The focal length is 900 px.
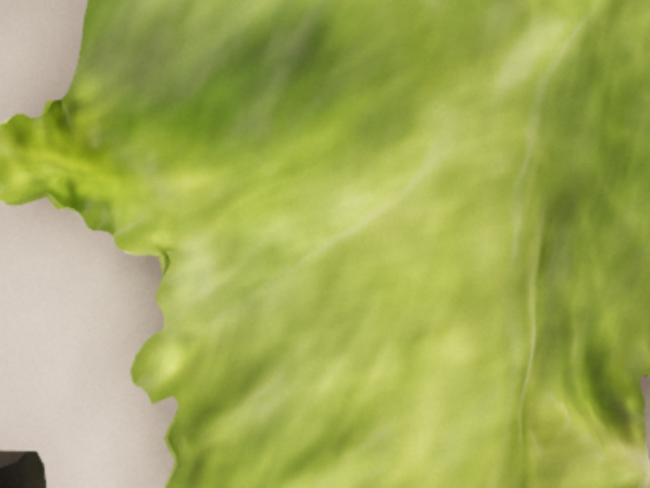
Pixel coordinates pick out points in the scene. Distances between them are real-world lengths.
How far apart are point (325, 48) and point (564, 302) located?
0.04m

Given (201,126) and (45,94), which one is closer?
(201,126)

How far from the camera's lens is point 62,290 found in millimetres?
129

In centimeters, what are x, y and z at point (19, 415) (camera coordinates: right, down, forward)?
(-4.3, 2.4, 12.9)

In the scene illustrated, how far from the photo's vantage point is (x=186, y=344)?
0.11m

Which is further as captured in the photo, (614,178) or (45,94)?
(45,94)

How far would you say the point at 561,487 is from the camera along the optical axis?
10.7 centimetres

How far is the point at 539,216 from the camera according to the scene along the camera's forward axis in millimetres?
97

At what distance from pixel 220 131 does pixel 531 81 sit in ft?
0.12

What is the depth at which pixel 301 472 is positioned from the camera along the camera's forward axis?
112 millimetres

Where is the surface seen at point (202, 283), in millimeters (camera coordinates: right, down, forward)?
(-14, 5, 106)

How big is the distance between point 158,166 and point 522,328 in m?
0.05

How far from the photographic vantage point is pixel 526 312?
99 mm

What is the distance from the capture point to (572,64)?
0.307 feet

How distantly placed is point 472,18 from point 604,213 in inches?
1.09

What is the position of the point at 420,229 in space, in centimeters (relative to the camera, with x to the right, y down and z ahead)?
(1.0, -0.2, 9.8)

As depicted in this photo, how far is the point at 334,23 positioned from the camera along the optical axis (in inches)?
3.81

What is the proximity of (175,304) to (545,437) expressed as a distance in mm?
47

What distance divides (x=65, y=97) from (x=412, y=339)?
53mm

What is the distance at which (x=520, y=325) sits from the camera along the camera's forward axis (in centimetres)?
9.8
